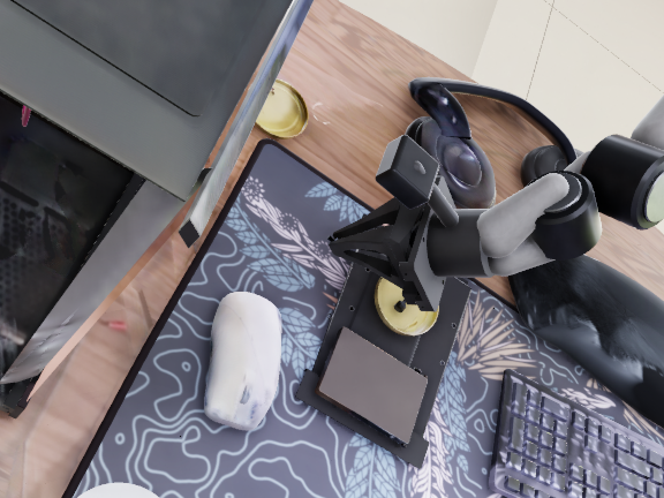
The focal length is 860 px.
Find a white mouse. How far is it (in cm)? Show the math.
Position in the image: (228, 384)
Edge pixels: (237, 428), (251, 293)
Span in the image = sqrt((251 - 237)^2 + (428 - 293)^2) = 136 px
Physical span ≈ 11.7 cm
Distance from the camera = focal length * physical span / span in the image = 860 * 11.7 / 136 = 74.0 cm
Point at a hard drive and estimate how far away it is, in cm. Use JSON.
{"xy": [352, 374], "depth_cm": 77.3}
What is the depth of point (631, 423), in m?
0.942
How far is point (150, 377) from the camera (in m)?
0.701
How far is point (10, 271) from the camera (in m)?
0.659
